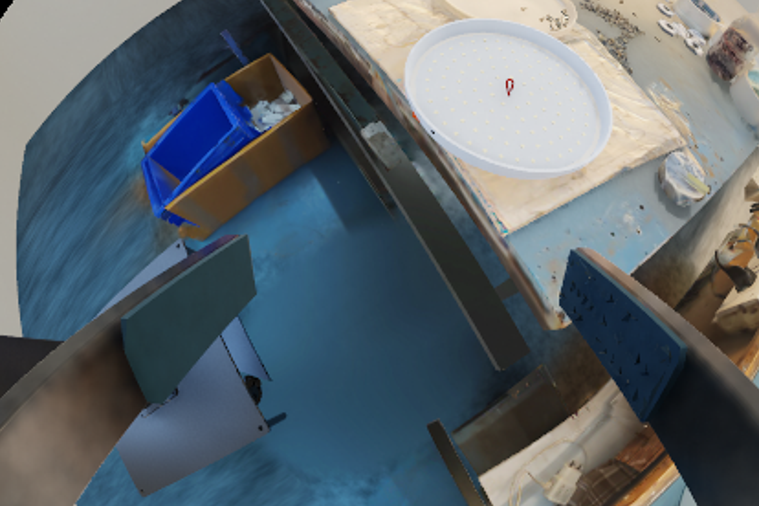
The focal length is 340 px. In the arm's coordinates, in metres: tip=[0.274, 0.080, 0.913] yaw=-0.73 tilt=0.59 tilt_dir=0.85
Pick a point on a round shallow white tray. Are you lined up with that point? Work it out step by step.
Round shallow white tray: pixel (514, 125)
Spot straight below the gripper: (411, 336)
Error right in the image ≈ 0.076 m
Error up in the image ≈ 0.145 m
Image right, in the arm's axes = (cos(yaw), sin(yaw)) = (cos(-0.73), sin(-0.73)) = (0.745, -0.667)
Image up, in the arm's axes = (-sin(yaw), cos(yaw)) = (0.667, 0.745)
Move = error right × image right + error up × image up = 0.076 × (0.745, -0.667) + 0.145 × (0.667, 0.745) = (0.153, 0.057) m
New position = tip + move = (0.274, 0.080) + (0.153, 0.057) = (0.427, 0.137) m
Distance to move = √(0.153² + 0.057²) = 0.163 m
Lined up (within 0.02 m)? 0.163 ≥ 0.02, so no
